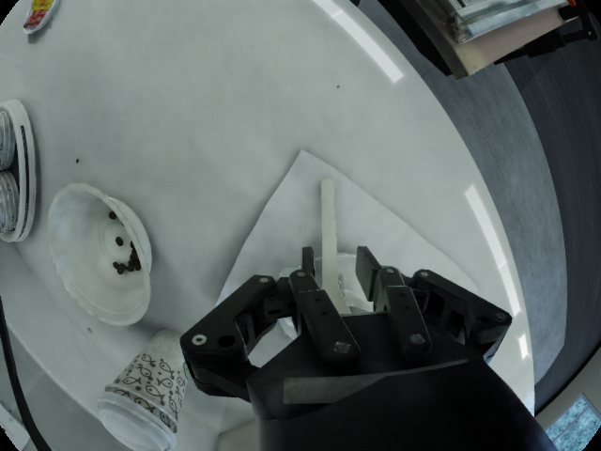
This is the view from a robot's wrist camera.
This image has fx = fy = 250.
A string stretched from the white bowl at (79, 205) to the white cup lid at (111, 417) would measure 22.0 centimetres.
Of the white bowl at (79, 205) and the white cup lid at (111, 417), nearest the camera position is the white cup lid.
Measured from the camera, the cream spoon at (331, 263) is 19.1 centimetres away.
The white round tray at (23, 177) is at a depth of 17.3 centimetres.
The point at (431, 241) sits 23.8 centimetres from the camera.
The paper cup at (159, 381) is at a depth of 18.7 centimetres.
